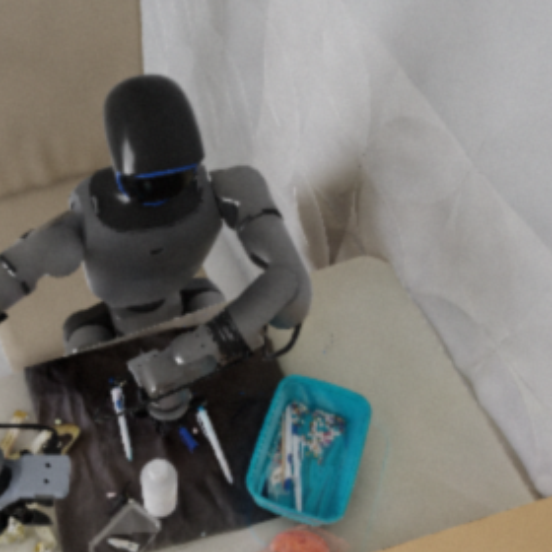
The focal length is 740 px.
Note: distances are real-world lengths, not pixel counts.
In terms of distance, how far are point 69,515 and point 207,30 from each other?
1.269m

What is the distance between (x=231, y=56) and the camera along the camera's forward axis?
1.748 metres

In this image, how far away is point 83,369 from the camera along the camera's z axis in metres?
1.183

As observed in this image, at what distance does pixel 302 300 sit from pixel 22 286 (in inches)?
14.51

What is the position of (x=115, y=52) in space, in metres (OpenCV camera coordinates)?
(-0.343, -0.468, 1.549)

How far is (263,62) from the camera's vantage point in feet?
5.280

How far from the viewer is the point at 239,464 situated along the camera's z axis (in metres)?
1.132

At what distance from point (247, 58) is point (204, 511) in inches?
40.12

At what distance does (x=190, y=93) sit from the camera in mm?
2190

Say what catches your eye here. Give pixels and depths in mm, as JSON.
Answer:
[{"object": "blue plastic tub", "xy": [326, 501], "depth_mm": 1113}]

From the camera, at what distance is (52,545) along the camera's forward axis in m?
1.020

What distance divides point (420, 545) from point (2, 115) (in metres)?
1.183

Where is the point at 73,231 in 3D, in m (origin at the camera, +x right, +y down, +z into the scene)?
(-0.277, -0.060, 0.982)

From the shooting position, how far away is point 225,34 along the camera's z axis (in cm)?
174.7

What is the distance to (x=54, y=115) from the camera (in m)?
1.606
